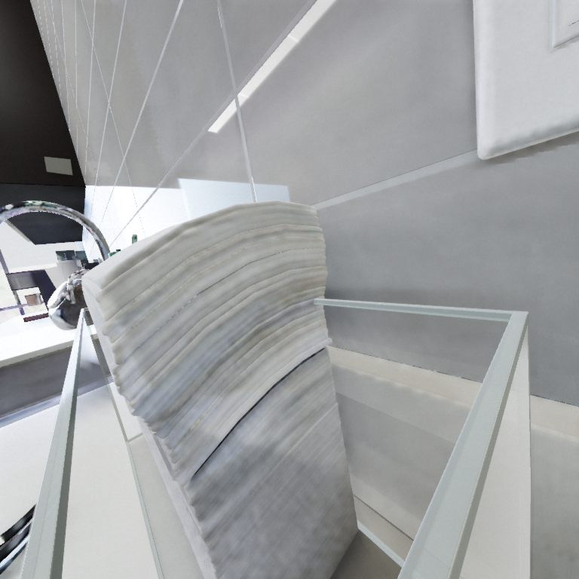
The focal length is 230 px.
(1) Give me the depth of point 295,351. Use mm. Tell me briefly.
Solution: Judging by eye, point 295,351 is 101 mm from the camera.
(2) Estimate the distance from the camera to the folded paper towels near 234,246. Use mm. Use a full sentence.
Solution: The folded paper towels near 234,246 are at a depth of 70 mm.
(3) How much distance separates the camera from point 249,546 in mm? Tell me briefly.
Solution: Measured from the camera, point 249,546 is 90 mm away.
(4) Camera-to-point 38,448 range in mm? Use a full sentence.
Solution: From where the picture was taken, point 38,448 is about 276 mm away.
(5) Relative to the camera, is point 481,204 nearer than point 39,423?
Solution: yes
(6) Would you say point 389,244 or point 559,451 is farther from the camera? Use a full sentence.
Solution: Of point 389,244 and point 559,451, the more distant from the viewpoint is point 389,244.
